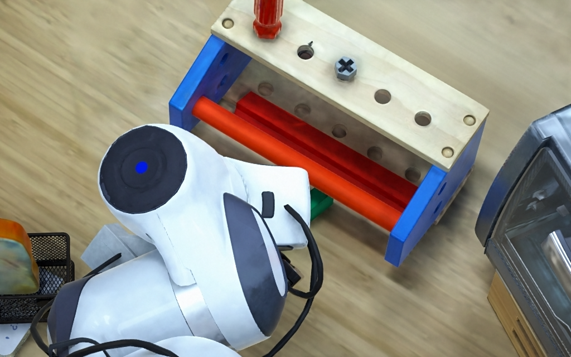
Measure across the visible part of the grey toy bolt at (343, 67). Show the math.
Actual size ≈ 2.0 cm
Endpoints: (334, 66), (356, 70)
Size in the image = √((356 − 334)² + (70 − 66)²) = 22 px
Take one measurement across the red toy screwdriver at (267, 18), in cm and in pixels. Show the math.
Actual size ≈ 2.1 cm
Endpoints: (255, 18), (279, 19)
Size in the image = √((279 − 255)² + (19 − 18)²) = 24 px
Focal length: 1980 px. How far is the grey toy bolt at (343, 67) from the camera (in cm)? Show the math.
Depth = focal length × actual size ÷ size in the image = 1980 × 2.0 ÷ 22 = 180.0 cm
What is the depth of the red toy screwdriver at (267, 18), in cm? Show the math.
Depth = focal length × actual size ÷ size in the image = 1980 × 2.1 ÷ 24 = 173.2 cm
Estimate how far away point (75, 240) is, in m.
1.791
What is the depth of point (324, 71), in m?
1.742
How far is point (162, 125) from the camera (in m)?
1.464
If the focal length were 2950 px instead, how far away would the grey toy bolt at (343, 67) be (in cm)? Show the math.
Depth = focal length × actual size ÷ size in the image = 2950 × 2.0 ÷ 22 = 268.2 cm
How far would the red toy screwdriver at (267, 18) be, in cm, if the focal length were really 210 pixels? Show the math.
Depth = focal length × actual size ÷ size in the image = 210 × 2.1 ÷ 24 = 18.4 cm
